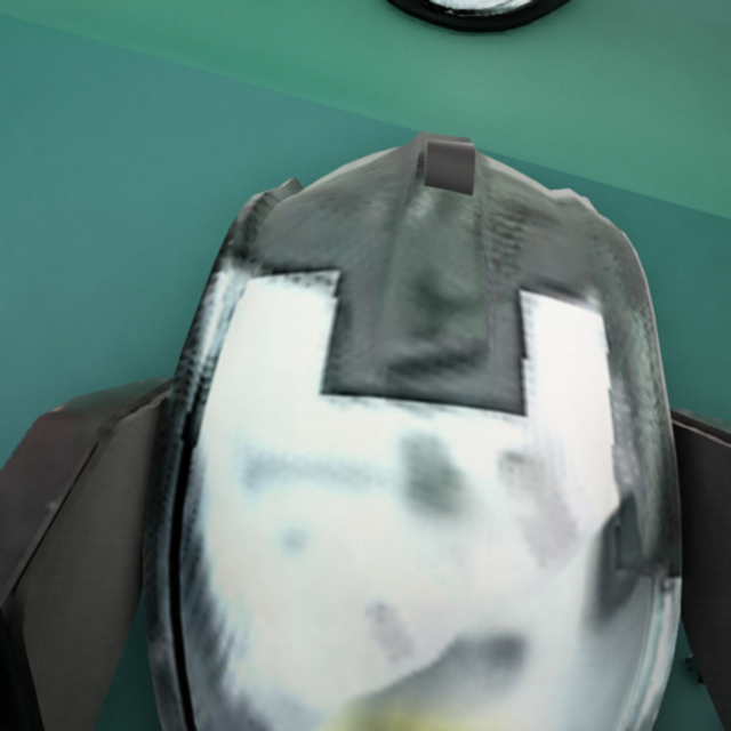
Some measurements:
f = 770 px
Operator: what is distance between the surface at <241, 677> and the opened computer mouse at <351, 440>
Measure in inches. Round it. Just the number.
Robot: 1
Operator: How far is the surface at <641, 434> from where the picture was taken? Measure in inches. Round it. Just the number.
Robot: 4
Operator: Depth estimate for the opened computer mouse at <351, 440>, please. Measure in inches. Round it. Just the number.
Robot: 3
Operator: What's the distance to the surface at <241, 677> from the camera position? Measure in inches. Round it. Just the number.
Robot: 3
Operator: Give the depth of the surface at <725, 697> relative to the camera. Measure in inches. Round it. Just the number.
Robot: 3
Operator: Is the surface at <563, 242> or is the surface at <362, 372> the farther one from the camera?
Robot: surface at <563, 242>
